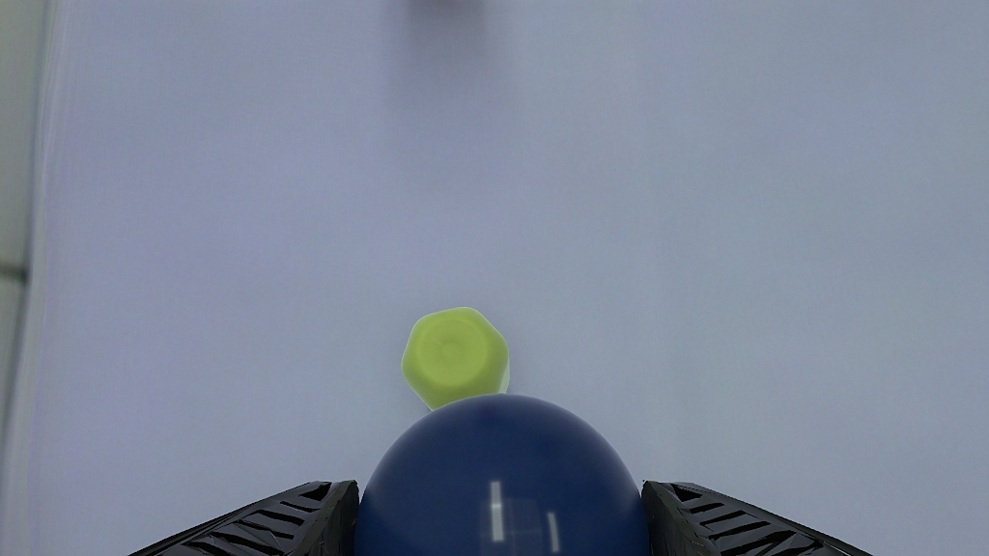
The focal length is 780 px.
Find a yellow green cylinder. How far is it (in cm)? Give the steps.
Pixel: (454, 347)
Opposite edges: (400, 369), (507, 344)
Size in the image = sqrt((507 - 400)**2 + (369 - 344)**2) = 110 px
Physical size ~ 2.0 cm
Distance = focal length * physical size / size in the image = 780 * 2.0 / 110 = 14.2 cm
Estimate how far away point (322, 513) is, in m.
0.084
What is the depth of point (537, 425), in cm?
8.6
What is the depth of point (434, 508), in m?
0.080
